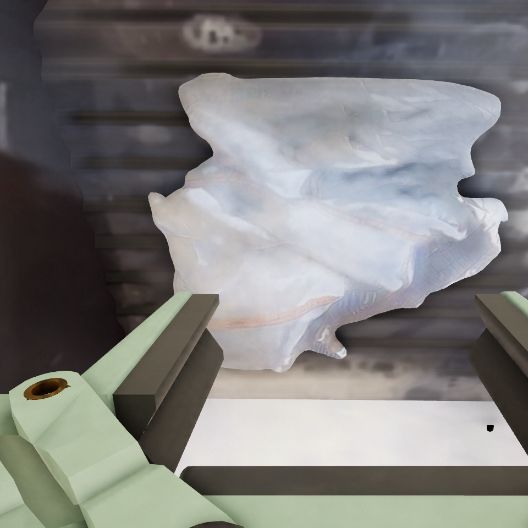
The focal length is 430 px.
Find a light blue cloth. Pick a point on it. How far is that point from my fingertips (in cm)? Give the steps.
Where the fingertips would meet: pixel (344, 310), depth ≈ 13.9 cm
Light blue cloth: pixel (340, 154), depth ≈ 17.0 cm
Ahead = object depth - fingertip depth = 17.0 - 13.9 = 3.1 cm
Right of the fingertips ≈ 0.0 cm
Down from the fingertips ≈ -5.8 cm
Straight-line distance = sqrt(ahead^2 + right^2 + down^2) = sqrt(3.1^2 + 0.0^2 + (-5.8)^2) = 6.6 cm
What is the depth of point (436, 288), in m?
0.211
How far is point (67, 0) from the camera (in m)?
0.174
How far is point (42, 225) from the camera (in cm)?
18.7
